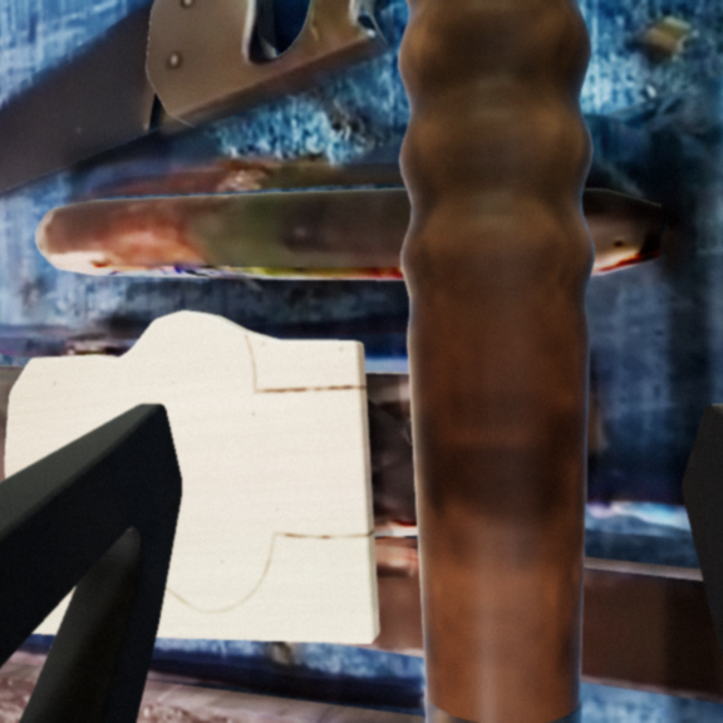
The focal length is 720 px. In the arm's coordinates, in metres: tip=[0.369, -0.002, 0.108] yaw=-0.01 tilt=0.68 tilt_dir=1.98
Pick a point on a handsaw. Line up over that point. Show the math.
Handsaw: at (69, 122)
Where the gripper would land: (476, 428)
Offset right in the picture ~ -0.278 m
Offset up in the picture ~ 0.148 m
Picture right, in the arm's axes = (cos(yaw), sin(yaw)) = (cos(-0.01), sin(-0.01)) = (1.000, -0.010)
Picture up, in the arm's axes = (-sin(yaw), cos(yaw)) = (0.010, 1.000)
Move = offset right * picture right + offset up * picture up = -0.278 * (1.000, -0.010) + 0.148 * (0.010, 1.000) = (-0.277, 0.151) m
New position = tip + move = (0.369, -0.002) + (-0.277, 0.151) = (0.092, 0.149) m
Distance to move = sqrt((-0.277)**2 + 0.151**2) = 0.315 m
Lined up before the move (within 0.02 m)? 0.315 >= 0.02, so no
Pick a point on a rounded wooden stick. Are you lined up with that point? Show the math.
Rounded wooden stick: at (170, 231)
Where the gripper would land: (476, 428)
Offset right in the picture ~ -0.190 m
Offset up in the picture ~ 0.075 m
Picture right, in the arm's axes = (cos(yaw), sin(yaw)) = (cos(-0.01), sin(-0.01)) = (1.000, -0.010)
Picture up, in the arm's axes = (-sin(yaw), cos(yaw)) = (0.010, 1.000)
Move = offset right * picture right + offset up * picture up = -0.190 * (1.000, -0.010) + 0.075 * (0.010, 1.000) = (-0.189, 0.077) m
New position = tip + move = (0.369, -0.002) + (-0.189, 0.077) = (0.180, 0.075) m
Distance to move = sqrt((-0.189)**2 + 0.077**2) = 0.204 m
Lined up (within 0.02 m)? 0.204 >= 0.02, so no
